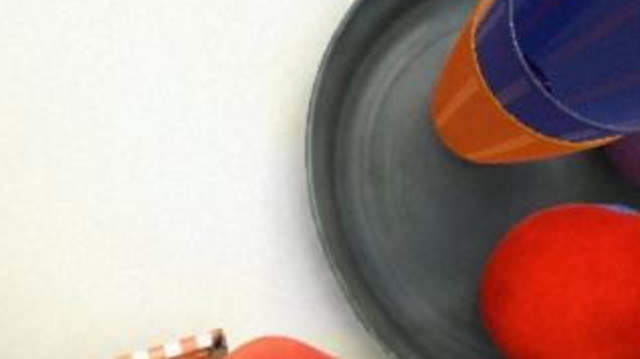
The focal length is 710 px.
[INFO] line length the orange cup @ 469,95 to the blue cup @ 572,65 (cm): 7
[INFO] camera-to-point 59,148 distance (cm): 32
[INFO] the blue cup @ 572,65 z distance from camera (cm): 33
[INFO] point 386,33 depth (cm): 36
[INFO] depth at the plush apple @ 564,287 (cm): 28
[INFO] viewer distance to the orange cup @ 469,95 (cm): 29
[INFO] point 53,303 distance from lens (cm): 31
